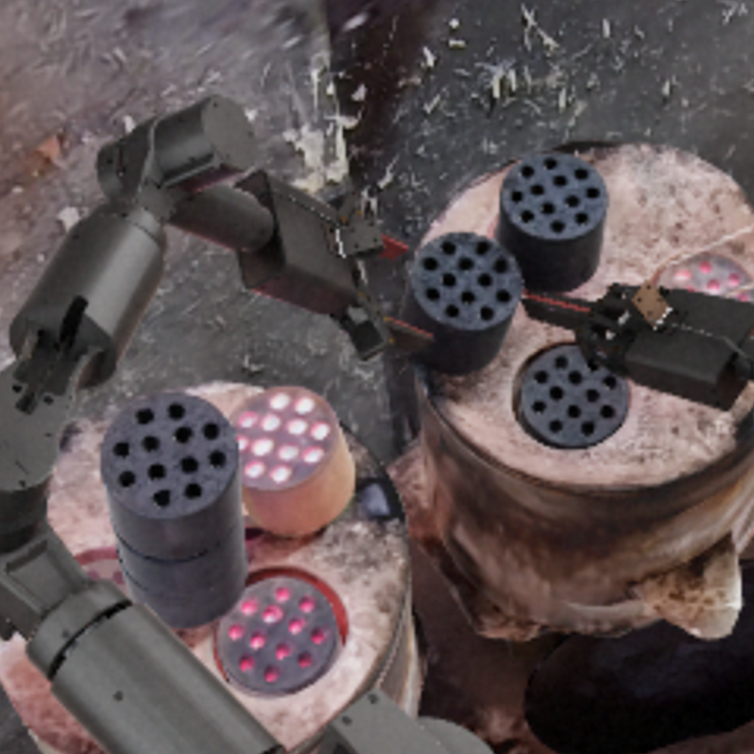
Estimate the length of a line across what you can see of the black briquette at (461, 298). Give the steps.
Real size ~ 13.0 cm
Edges: (440, 373), (479, 235)
Apparent size = sqrt((479 - 440)**2 + (373 - 235)**2) = 143 px
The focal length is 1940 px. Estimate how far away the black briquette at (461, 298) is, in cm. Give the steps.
Distance = focal length * real size / apparent size = 1940 * 13.0 / 143 = 176.4 cm
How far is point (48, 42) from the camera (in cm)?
154.5
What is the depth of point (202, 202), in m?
1.46
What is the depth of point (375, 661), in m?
1.63
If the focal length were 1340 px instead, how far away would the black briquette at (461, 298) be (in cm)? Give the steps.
Distance = focal length * real size / apparent size = 1340 * 13.0 / 143 = 121.8 cm
